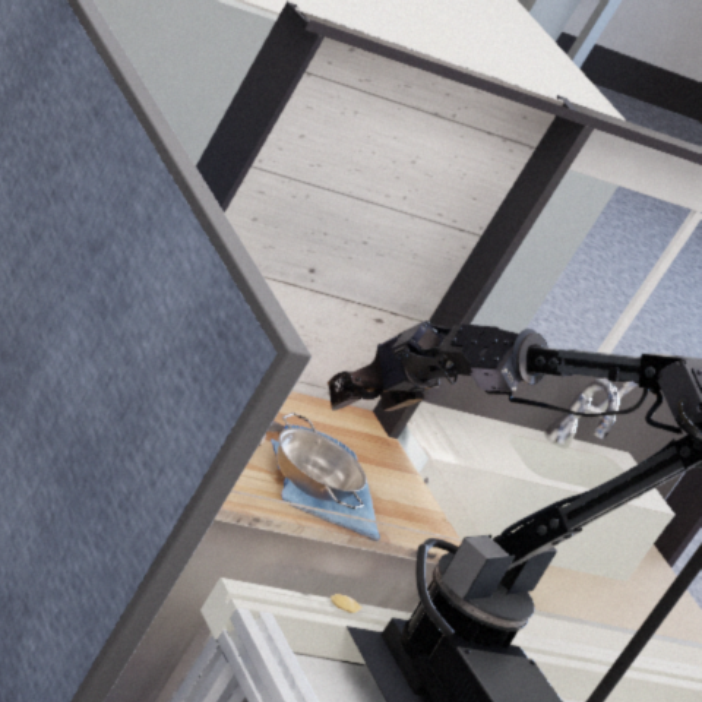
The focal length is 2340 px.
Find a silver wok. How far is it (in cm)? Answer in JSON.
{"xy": [322, 459], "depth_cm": 235.7}
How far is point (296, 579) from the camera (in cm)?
233.4
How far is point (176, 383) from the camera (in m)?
2.04
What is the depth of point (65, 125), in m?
2.32
